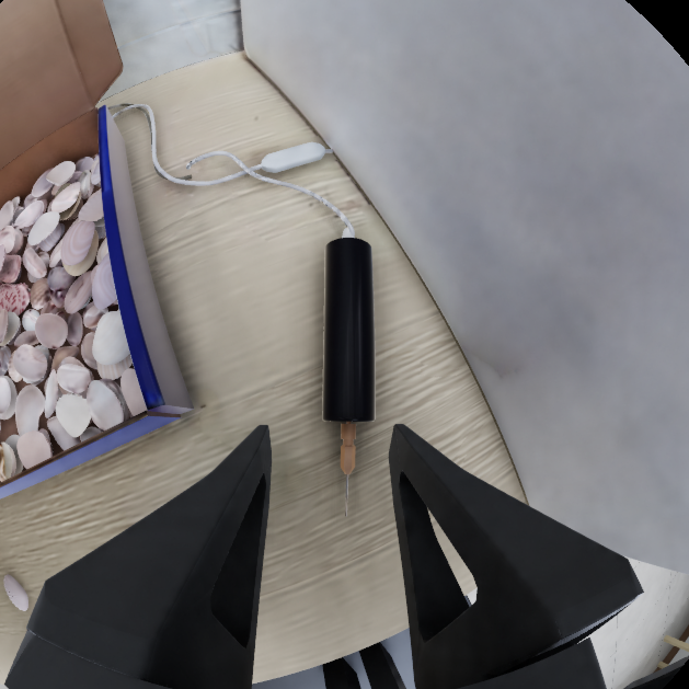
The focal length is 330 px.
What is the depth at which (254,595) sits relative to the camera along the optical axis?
64mm

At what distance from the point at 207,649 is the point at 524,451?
0.164 metres

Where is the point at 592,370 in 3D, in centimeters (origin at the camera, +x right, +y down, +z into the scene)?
(8.8, 0.8, 9.3)

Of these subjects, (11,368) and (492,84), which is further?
(11,368)

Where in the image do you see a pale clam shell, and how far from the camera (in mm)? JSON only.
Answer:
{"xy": [33, 365], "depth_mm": 118}

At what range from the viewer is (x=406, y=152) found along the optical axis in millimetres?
132

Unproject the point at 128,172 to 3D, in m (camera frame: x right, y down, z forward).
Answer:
(-0.142, -0.120, 0.168)

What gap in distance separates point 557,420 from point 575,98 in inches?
4.68

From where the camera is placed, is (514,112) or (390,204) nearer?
(514,112)

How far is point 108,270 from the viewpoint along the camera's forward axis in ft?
0.444

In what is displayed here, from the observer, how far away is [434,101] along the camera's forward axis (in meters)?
0.100

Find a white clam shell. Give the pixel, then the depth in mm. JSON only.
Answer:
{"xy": [99, 399], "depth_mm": 126}

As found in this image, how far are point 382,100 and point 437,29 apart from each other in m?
0.051

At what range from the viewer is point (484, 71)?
7.3 cm

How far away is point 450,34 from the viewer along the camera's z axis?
2.84 inches

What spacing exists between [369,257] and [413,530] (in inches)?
4.74

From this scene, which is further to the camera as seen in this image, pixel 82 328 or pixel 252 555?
pixel 82 328

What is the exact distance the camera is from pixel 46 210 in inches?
5.97

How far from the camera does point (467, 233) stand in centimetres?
12.7
